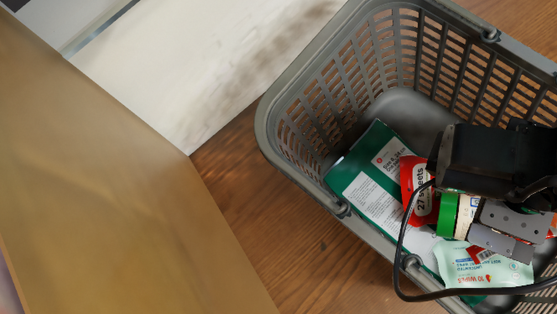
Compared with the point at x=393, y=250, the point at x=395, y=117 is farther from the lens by 12.0 in.
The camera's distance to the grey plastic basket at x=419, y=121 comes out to 35.5 in.
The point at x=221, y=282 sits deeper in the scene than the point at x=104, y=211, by 8.0 in.
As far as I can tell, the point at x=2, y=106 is 16.6 in from the camera.
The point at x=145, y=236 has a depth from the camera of 21.0 in.
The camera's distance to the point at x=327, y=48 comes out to 27.8 in.
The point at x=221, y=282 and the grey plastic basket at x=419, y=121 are 16.9 in apart.
